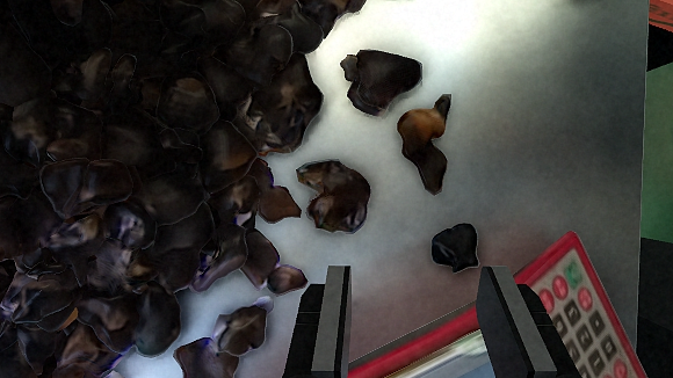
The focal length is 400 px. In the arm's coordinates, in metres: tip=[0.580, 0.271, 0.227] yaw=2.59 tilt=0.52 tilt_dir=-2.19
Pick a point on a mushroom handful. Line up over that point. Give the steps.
Mushroom handful: pixel (43, 232)
Spot straight below the gripper: (378, 227)
Gap right in the picture ~ -0.211 m
Gap up in the picture ~ 0.005 m
Picture right, in the arm's axes = (cos(yaw), sin(yaw)) = (cos(2.59), sin(2.59)) = (-0.852, 0.524)
Picture up, in the arm's axes = (-sin(yaw), cos(yaw)) = (-0.524, -0.852)
Move = gap right * picture right + gap up * picture up = -0.211 * (-0.852, 0.524) + 0.005 * (-0.524, -0.852) = (0.177, -0.115) m
New position = tip + move = (0.580, 0.271) + (0.177, -0.115) = (0.757, 0.156) m
Distance to move = sqrt(0.177**2 + (-0.115)**2) = 0.211 m
Lined up before the move (within 0.02 m)? 0.211 >= 0.02, so no
